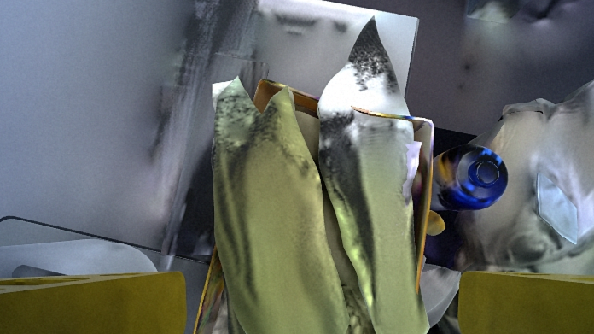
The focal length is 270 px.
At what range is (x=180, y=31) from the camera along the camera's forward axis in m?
0.24

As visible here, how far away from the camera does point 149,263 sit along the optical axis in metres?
0.20

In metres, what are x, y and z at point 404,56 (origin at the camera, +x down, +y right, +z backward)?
(-0.091, 0.089, -0.226)

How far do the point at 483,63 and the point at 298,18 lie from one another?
3.481 feet

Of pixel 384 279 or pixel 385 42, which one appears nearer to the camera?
pixel 384 279

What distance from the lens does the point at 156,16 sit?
0.805 feet

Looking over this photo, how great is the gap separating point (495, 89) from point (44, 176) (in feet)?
4.03

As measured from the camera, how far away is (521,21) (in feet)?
3.35

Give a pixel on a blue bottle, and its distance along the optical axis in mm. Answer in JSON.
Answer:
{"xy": [480, 189], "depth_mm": 267}

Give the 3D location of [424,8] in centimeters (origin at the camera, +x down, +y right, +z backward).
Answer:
(-60.9, 49.6, -105.2)

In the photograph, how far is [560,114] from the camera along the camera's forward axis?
0.39m

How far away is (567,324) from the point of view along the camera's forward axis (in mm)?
37

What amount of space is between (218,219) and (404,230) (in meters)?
0.11

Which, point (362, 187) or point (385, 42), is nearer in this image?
point (362, 187)

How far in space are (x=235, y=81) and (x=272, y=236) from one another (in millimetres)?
98

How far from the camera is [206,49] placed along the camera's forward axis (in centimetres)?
23.7

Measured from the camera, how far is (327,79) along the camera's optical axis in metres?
0.23

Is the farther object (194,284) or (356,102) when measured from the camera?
(194,284)
